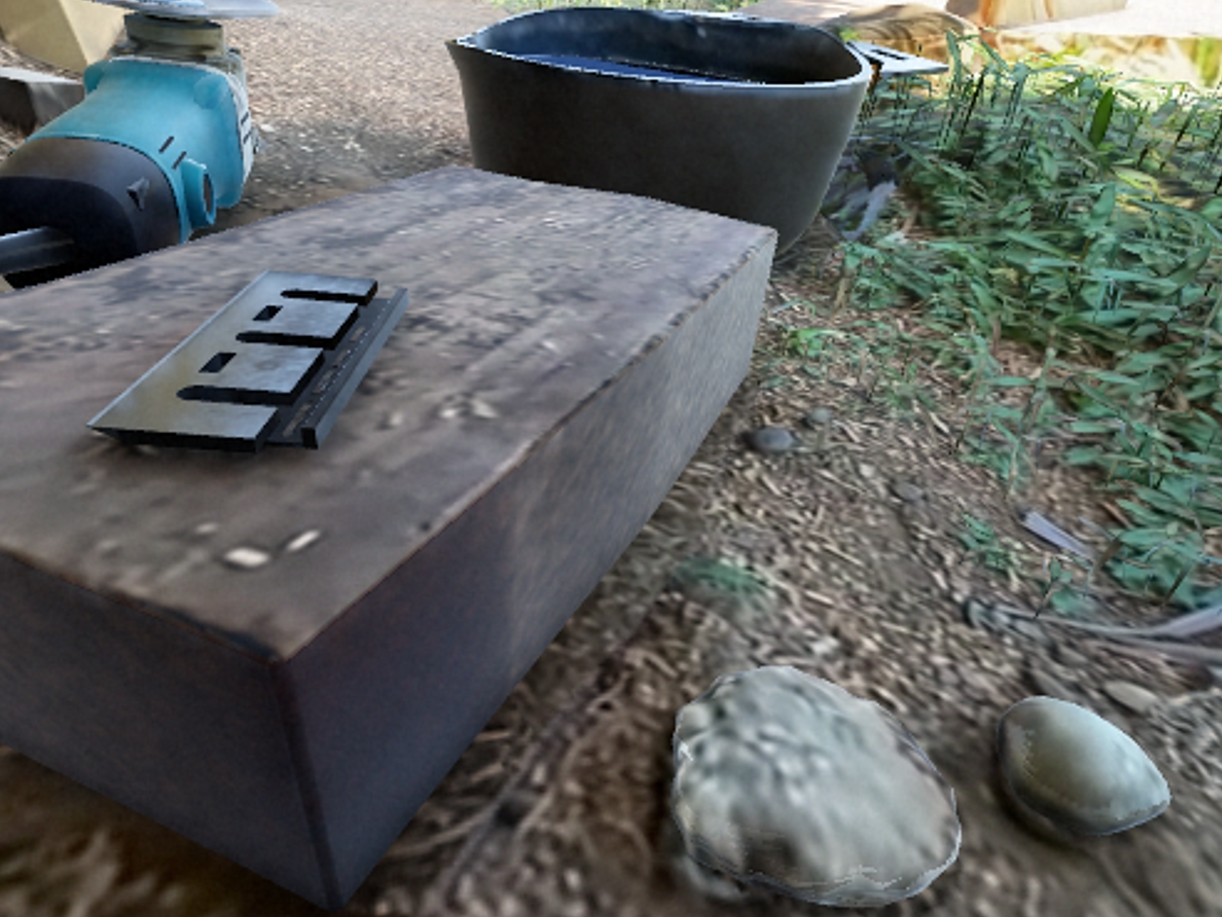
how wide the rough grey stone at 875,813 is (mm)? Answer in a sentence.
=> The span of the rough grey stone at 875,813 from edge to edge is 59 mm.
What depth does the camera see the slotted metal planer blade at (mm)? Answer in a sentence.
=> Along the camera's viewing axis, the slotted metal planer blade is 146 mm out.
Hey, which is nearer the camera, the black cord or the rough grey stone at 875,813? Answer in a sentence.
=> Of the black cord and the rough grey stone at 875,813, the one in front from the camera's view is the rough grey stone.
